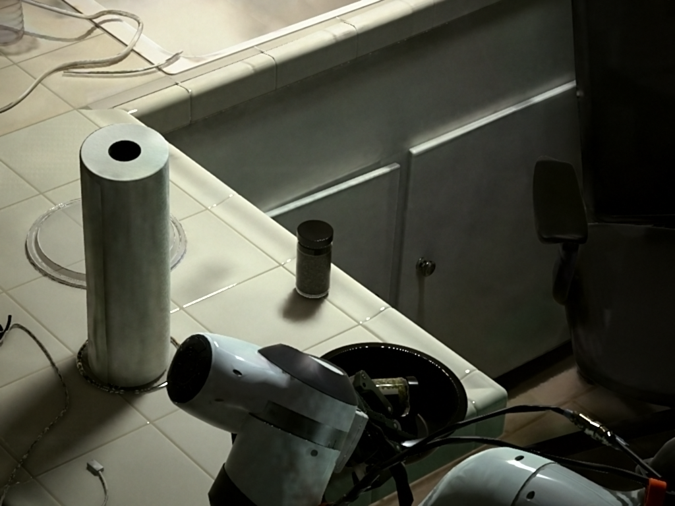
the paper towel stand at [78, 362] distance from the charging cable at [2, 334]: 0.10 m
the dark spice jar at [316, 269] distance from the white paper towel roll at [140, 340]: 0.27 m
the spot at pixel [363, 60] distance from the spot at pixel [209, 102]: 0.30 m
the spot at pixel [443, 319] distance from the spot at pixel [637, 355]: 0.48 m
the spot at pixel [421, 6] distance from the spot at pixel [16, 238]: 0.84 m
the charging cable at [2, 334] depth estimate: 2.41 m
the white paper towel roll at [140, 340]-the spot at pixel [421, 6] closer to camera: The white paper towel roll at [140, 340]
